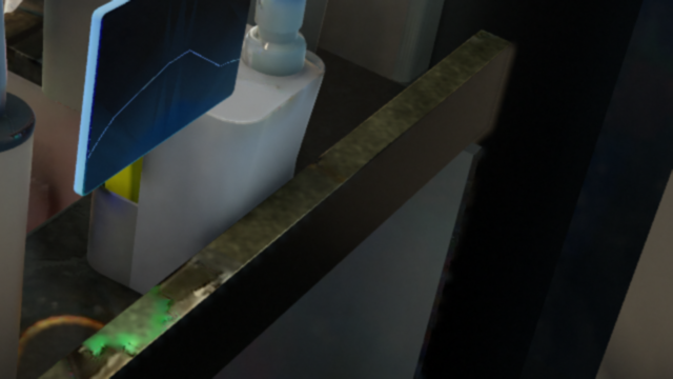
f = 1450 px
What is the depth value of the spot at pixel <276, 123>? The camera is 832 millimeters from the spot at pixel <276, 123>.
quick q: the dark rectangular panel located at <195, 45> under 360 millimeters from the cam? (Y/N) N
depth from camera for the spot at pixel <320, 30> Close to 1129 millimeters.
